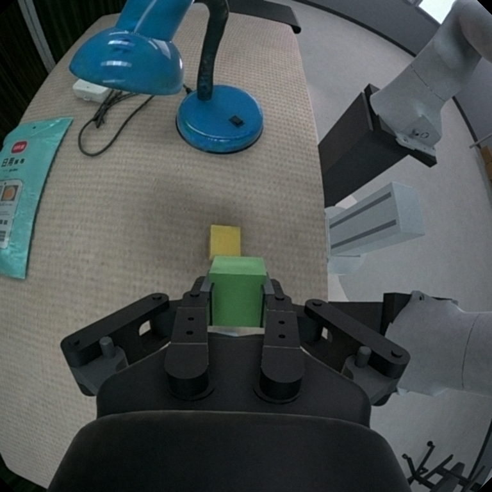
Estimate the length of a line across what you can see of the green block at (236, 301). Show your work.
Real span ~ 4.7 cm
Opposite edges: (235, 326), (238, 256)
Span in pixels = sqrt((238 - 235)**2 + (326 - 256)**2) = 70 px
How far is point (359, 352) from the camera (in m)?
0.073
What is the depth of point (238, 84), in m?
0.364
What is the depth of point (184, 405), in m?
0.050
